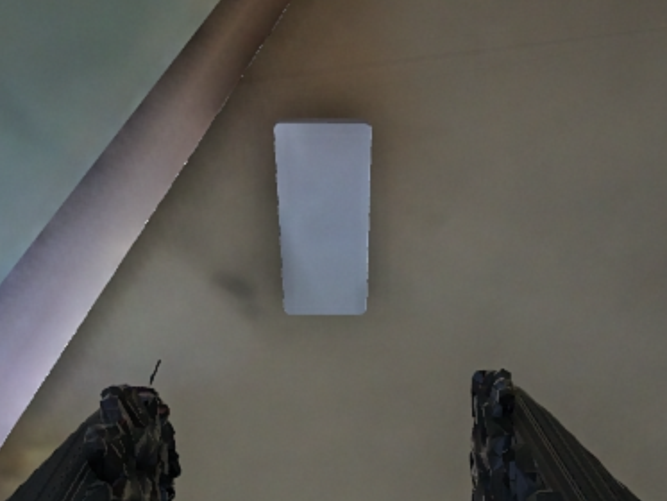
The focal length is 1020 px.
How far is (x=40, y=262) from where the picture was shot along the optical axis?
5.48 inches

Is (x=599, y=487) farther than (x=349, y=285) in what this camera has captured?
No

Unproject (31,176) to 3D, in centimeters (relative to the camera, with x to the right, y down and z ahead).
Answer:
(-3.6, -0.9, 12.3)

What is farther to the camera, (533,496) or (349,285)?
(349,285)

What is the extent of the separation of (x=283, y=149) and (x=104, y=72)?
26 mm

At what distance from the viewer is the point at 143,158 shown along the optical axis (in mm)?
130

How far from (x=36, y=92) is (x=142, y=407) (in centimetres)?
4.6

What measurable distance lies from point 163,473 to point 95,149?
43mm

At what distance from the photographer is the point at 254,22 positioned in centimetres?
12.0

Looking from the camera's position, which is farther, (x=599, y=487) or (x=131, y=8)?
(x=131, y=8)

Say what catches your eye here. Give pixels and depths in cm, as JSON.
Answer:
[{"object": "small pale rectangle", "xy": [320, 235], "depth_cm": 14.0}]

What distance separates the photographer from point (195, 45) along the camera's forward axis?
12.2cm

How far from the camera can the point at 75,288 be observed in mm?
142

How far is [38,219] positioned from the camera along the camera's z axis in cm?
12.7

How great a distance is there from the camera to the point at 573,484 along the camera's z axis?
7.4 centimetres

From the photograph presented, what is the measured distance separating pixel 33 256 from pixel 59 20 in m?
0.04

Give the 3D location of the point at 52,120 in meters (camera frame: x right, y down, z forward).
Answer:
(-0.032, -0.015, 0.119)

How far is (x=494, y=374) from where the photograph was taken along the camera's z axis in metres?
0.09
